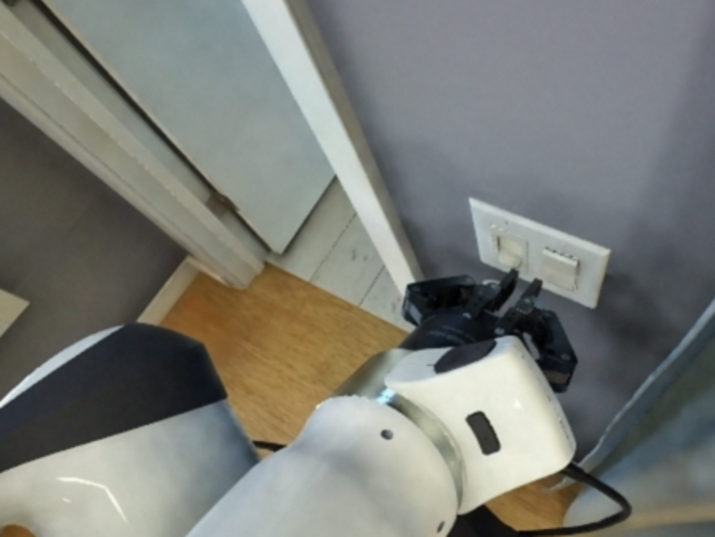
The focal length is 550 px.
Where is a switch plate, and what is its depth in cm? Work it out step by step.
Position in the image: (521, 234)
Endpoints: (475, 231), (603, 279)
Size in the image = sqrt((603 - 475)^2 + (279 - 231)^2) = 137 px
Actual size ≈ 11.3 cm
Distance = focal length * actual size / size in the image = 550 * 11.3 / 137 = 45.4 cm
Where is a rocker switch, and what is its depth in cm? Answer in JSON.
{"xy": [554, 272], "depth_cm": 46.8}
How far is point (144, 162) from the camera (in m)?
1.306
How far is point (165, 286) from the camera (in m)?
1.796
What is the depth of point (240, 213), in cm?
163.8
